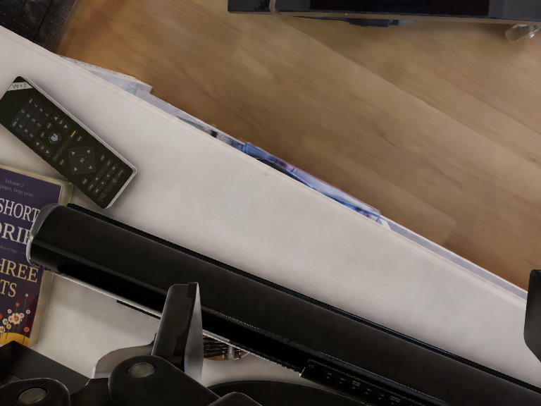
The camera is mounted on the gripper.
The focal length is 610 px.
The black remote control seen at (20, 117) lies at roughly 643 mm from the camera.
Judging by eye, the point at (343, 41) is 1233 mm from the camera.
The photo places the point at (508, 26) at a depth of 1191 mm.
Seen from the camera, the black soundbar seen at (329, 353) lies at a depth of 572 mm.
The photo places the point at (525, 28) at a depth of 1123 mm.
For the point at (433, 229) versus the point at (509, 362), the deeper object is the point at (433, 229).
